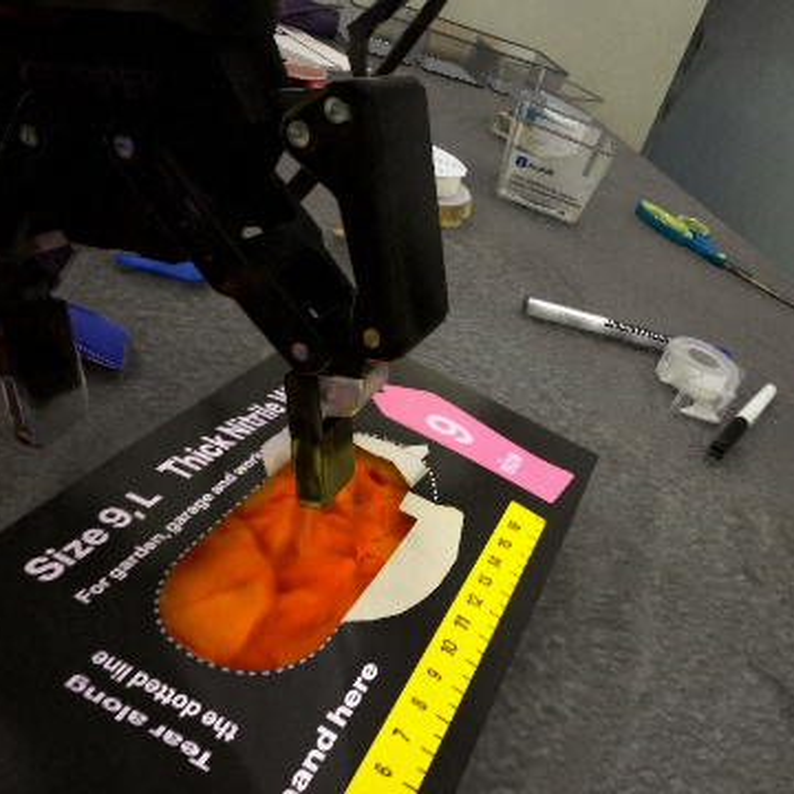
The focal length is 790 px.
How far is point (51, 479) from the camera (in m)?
0.29
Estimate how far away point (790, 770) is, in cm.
29.9
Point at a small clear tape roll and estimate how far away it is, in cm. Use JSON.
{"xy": [702, 384], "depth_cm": 50.2}
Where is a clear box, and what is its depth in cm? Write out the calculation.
Position in the image: (565, 170)
Opposite edges: (507, 144), (599, 181)
Span in the image = sqrt((599 - 507)^2 + (181 - 144)^2) = 99 px
Real span: about 9.0 cm
Distance = focal length * real span / span in the image = 790 * 9.0 / 99 = 71.8 cm
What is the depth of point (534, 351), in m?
0.51
